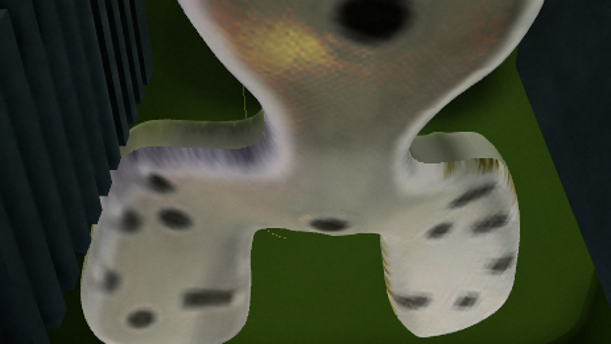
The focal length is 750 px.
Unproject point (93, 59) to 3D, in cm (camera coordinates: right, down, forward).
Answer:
(-1.9, -1.0, 6.7)

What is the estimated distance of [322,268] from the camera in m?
0.20

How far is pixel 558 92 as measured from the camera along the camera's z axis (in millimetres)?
71

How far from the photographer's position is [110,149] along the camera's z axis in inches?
2.86

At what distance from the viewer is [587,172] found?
0.06 m

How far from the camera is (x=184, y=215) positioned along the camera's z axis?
10.5cm

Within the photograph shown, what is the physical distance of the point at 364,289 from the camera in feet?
0.69

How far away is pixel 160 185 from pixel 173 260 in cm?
1.7

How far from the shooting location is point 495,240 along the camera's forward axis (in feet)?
0.37

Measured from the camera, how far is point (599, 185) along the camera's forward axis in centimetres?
6.1

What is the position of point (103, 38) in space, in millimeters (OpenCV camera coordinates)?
(-19, -12, 70)

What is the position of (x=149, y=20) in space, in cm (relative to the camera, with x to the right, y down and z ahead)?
(-3.3, -3.2, 15.9)

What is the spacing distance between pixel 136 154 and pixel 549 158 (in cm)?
11.5

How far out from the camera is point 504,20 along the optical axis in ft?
0.21

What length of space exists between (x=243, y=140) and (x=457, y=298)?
5.5 centimetres

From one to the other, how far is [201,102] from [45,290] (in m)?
0.12

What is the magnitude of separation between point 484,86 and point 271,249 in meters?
0.07
